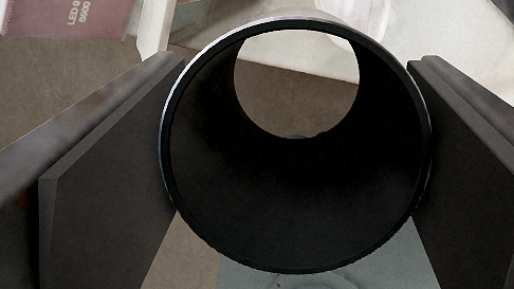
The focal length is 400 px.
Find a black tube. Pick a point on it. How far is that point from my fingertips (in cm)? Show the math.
Where the fingertips would meet: at (296, 117), depth: about 9.3 cm
Black tube: at (368, 167), depth: about 9.7 cm
Ahead = object depth - fingertip depth = 9.7 - 9.3 = 0.4 cm
Right of the fingertips: about 1.7 cm
Down from the fingertips: about 1.2 cm
Distance = sqrt(ahead^2 + right^2 + down^2) = sqrt(0.4^2 + 1.7^2 + 1.2^2) = 2.1 cm
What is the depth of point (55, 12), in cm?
25.9
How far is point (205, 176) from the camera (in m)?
0.086
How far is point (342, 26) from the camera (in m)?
0.062
